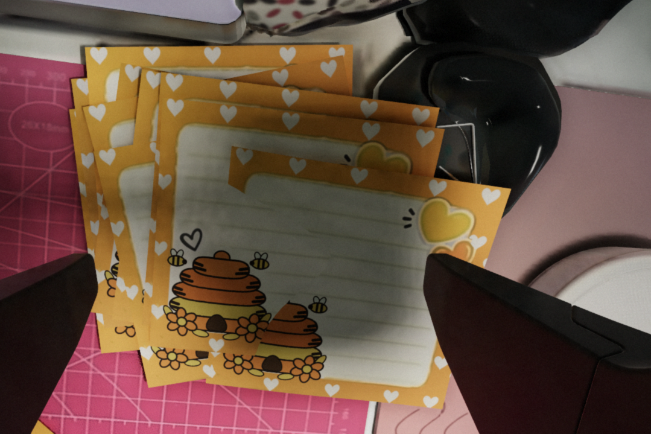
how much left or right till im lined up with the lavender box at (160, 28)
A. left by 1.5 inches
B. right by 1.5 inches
A.
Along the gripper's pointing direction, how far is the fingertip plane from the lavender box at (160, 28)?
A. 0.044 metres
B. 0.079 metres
B.
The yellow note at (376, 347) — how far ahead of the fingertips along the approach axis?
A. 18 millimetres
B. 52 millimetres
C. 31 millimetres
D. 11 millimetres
B.
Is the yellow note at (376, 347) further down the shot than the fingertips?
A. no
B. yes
B.
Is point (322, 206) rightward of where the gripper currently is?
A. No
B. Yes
B.
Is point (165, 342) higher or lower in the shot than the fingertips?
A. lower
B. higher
A.
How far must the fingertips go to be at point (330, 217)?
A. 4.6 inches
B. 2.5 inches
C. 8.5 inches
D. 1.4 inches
B.
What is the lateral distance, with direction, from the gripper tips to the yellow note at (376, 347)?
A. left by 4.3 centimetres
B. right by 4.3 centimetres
B.
